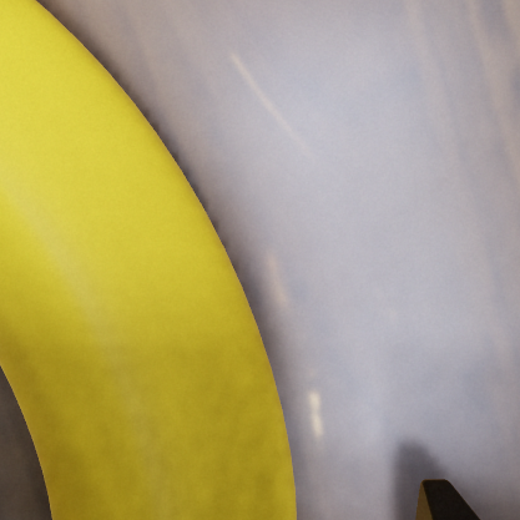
Laterally, the point at 400,489 lies away from the gripper tips by 3.7cm right.
The point at 467,368 is located 5.3cm from the end effector's fingertips.
